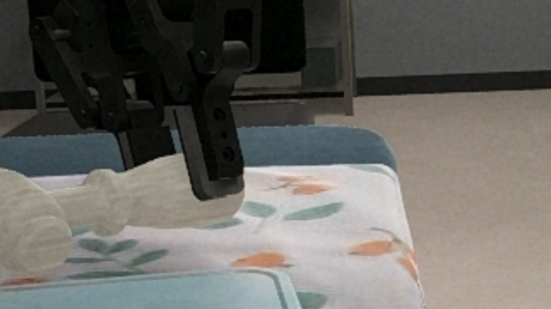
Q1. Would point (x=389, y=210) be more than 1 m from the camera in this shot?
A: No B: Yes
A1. A: No

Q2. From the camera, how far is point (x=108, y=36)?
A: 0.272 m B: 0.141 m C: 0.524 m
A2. C: 0.524 m

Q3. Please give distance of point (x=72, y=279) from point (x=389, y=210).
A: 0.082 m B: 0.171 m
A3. B: 0.171 m

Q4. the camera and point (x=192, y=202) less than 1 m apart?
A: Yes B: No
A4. A: Yes

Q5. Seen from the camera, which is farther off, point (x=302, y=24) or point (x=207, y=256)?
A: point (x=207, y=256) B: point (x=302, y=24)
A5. B: point (x=302, y=24)

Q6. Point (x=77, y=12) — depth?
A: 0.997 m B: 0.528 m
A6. B: 0.528 m

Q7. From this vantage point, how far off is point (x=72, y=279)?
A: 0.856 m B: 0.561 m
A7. B: 0.561 m

